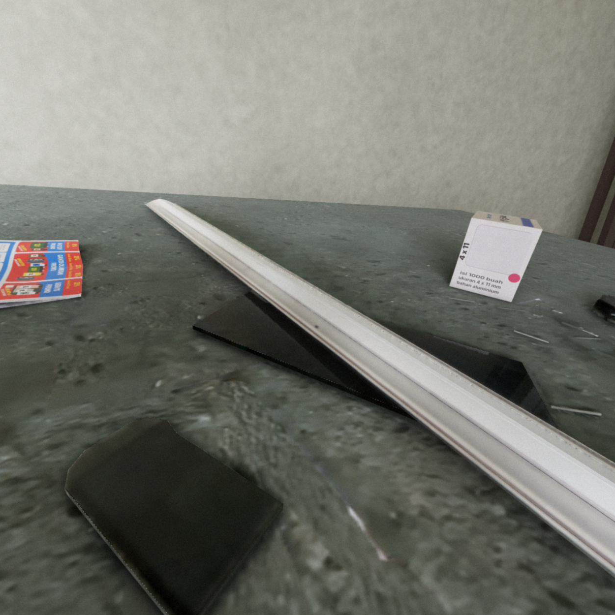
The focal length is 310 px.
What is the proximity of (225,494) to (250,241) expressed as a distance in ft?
1.700

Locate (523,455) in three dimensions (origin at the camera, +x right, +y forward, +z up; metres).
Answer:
(0.122, 0.175, -0.084)

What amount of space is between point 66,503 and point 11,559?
0.082ft

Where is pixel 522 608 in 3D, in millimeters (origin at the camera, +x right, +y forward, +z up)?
(93, 134, -130)

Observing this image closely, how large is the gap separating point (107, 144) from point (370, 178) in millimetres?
948

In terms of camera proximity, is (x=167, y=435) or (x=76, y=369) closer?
(x=167, y=435)

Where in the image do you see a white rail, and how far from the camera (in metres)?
(465,425), 0.195 metres

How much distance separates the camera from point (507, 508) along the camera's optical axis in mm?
174

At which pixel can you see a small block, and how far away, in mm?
(185,539), 139 mm

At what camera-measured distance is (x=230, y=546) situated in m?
0.139

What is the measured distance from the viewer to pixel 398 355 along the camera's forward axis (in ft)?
0.821

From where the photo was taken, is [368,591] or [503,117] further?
[503,117]

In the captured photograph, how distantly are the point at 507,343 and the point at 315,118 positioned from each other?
107.4 centimetres

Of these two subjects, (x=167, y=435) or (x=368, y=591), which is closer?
(x=368, y=591)

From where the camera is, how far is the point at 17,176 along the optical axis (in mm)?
927

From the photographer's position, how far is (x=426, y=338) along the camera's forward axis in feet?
1.063

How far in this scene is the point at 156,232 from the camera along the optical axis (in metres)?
0.613

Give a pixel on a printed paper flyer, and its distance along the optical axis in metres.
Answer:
(16, 268), 0.385 metres

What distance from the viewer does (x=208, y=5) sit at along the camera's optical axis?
35.15 inches

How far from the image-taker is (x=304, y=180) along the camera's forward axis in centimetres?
120.3

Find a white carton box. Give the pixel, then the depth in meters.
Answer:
[488, 263], 0.457 meters
